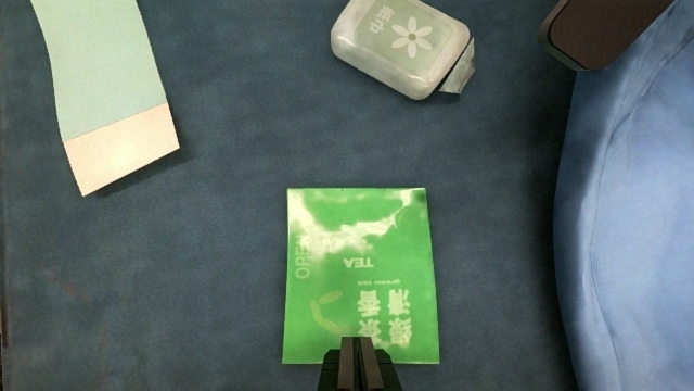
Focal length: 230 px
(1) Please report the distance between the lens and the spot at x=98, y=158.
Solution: That's 139 millimeters.
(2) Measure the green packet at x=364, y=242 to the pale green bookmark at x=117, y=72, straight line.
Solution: approx 201 millimeters
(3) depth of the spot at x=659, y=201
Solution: Looks like 121 millimeters.
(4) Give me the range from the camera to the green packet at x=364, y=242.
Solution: 130 millimeters or so.
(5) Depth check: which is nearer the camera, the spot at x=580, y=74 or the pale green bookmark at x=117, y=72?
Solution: The spot at x=580, y=74, I think.
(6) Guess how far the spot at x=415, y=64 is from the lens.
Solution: 136 millimeters, roughly.
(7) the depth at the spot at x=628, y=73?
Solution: Close to 104 millimeters.
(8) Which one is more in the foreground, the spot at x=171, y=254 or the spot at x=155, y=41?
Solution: The spot at x=171, y=254 is closer to the camera.
